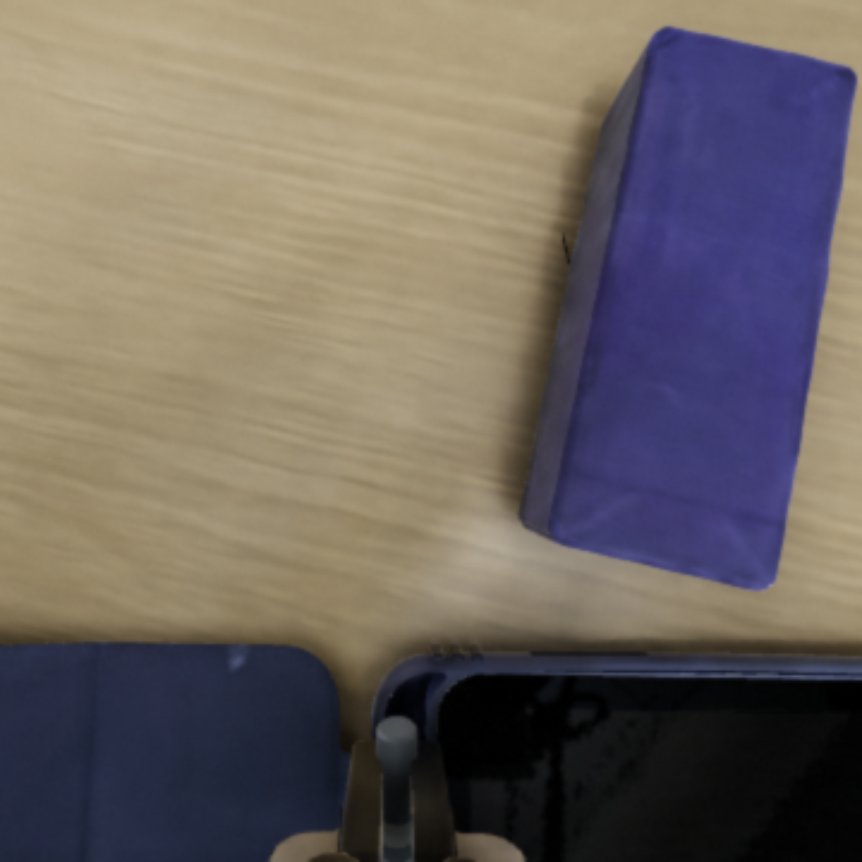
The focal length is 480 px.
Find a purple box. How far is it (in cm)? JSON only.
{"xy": [683, 144], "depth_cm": 10.9}
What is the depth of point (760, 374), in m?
0.103
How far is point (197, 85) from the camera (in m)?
0.143
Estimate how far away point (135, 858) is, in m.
0.120
